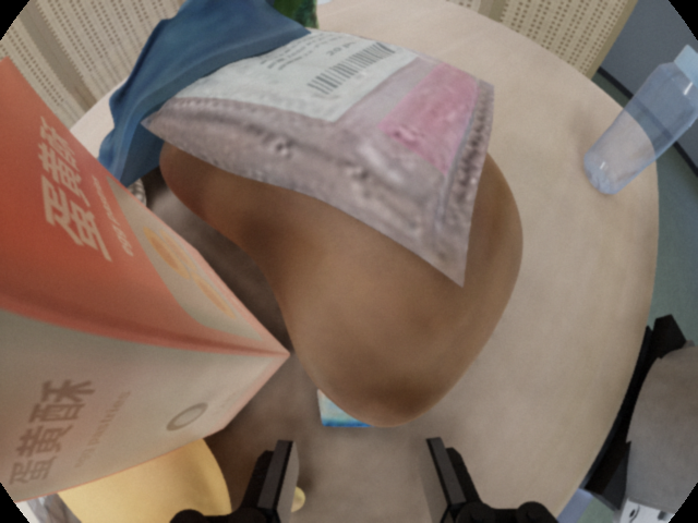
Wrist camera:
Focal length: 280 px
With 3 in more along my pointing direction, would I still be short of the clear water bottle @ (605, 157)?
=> Yes
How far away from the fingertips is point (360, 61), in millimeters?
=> 165
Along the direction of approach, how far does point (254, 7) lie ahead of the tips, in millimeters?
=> 46
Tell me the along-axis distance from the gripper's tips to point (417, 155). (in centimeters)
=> 0.6
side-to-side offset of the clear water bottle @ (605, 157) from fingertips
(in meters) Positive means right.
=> +0.222
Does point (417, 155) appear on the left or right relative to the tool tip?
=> right
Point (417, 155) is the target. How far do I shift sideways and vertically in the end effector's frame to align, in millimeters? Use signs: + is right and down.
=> +17, -118
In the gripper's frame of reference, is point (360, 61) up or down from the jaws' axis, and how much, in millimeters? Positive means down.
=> -163
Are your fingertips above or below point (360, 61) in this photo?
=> Below
